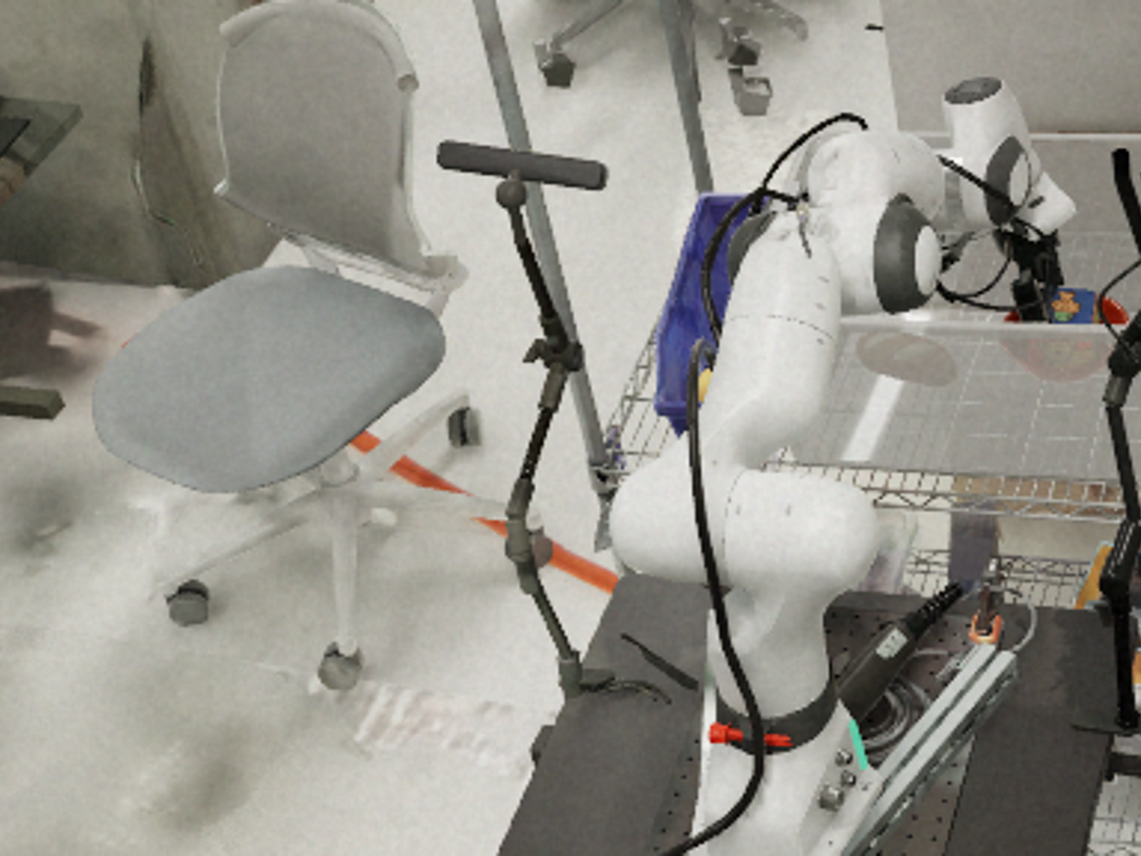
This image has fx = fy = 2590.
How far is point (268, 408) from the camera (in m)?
3.893
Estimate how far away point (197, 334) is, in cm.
406.1
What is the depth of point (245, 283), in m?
4.145
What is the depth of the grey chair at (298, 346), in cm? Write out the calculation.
Physical size ≈ 53.9 cm
Edges: (98, 379), (439, 323)
Apparent size = √((439 - 98)² + (379 - 323)²) = 346 px
Depth = focal length · physical size / apparent size = 2590 · 53.9 / 346 = 403.5 cm
